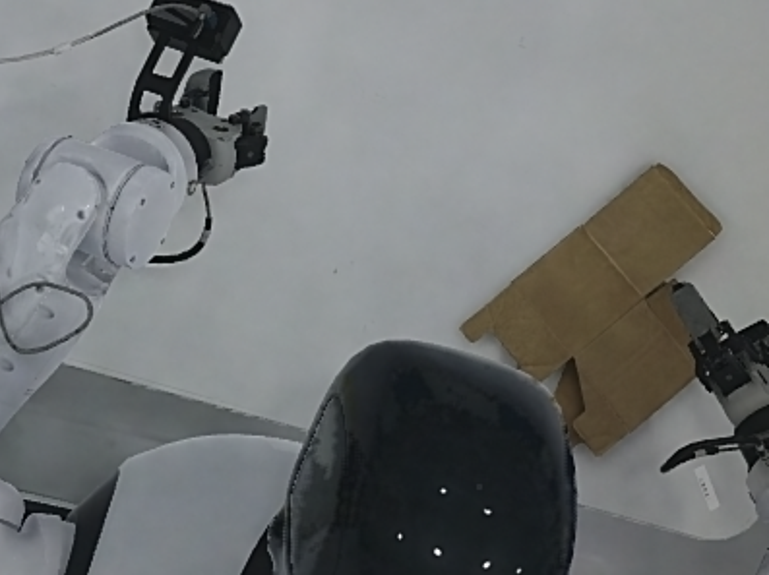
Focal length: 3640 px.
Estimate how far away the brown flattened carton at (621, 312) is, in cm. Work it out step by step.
Physical size ≈ 16.0 cm
Edges: (559, 241), (685, 386)
Size in the image = sqrt((685 - 559)^2 + (386 - 241)^2) = 192 px
Depth = focal length * physical size / size in the image = 3640 * 16.0 / 192 = 303.3 cm
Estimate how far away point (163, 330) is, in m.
2.965
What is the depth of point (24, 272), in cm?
262.5
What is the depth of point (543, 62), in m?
3.058
